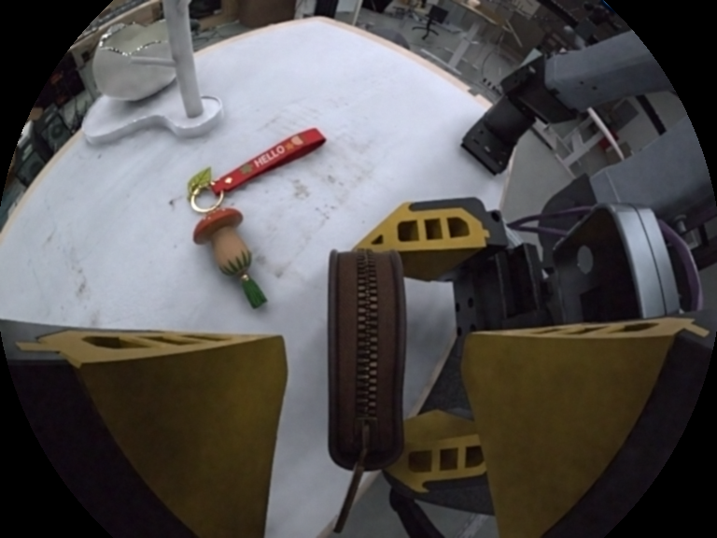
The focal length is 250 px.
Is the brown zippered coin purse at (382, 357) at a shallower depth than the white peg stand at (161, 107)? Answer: yes
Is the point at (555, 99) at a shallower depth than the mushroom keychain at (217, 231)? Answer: no
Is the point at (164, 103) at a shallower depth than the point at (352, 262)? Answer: no
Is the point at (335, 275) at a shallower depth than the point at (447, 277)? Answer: yes
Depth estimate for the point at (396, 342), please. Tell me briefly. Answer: Estimated at 72 millimeters.
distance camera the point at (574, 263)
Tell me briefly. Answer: Roughly 63 millimeters from the viewpoint.
